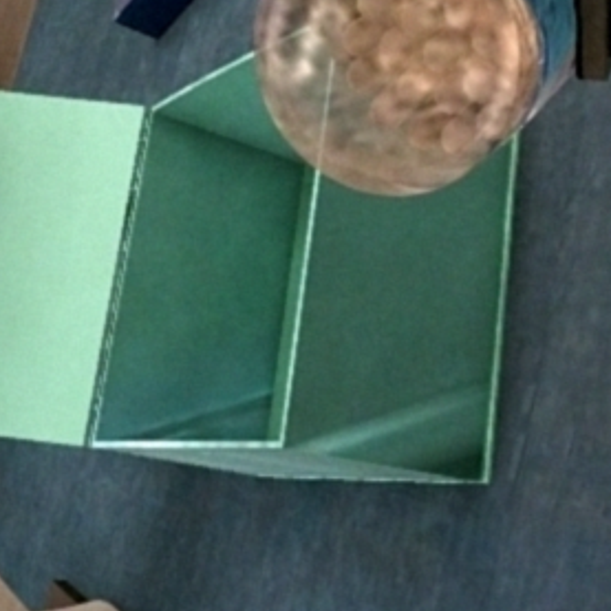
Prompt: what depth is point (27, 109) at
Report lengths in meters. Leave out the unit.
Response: 0.548

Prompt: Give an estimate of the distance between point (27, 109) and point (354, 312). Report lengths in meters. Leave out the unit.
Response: 0.232

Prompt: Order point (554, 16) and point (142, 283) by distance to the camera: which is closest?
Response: point (554, 16)

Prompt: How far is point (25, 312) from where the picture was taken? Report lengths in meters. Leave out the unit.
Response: 0.527

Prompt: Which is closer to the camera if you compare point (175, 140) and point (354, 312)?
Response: point (354, 312)

